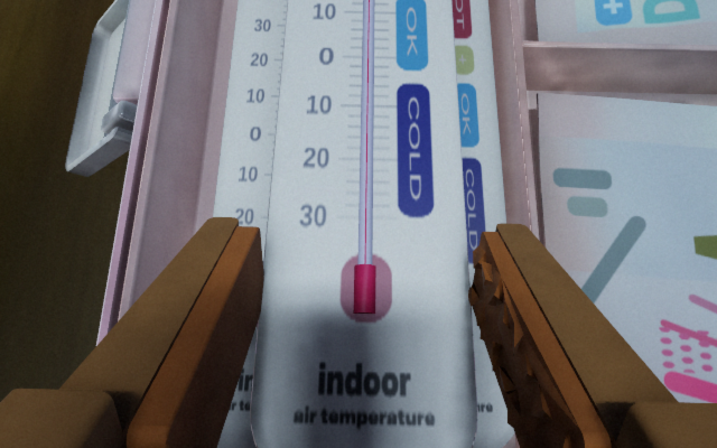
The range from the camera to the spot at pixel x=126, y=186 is 0.089 m.
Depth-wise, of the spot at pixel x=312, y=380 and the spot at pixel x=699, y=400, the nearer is the spot at pixel x=312, y=380.
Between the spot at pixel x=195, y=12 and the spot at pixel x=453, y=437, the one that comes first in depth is the spot at pixel x=453, y=437.
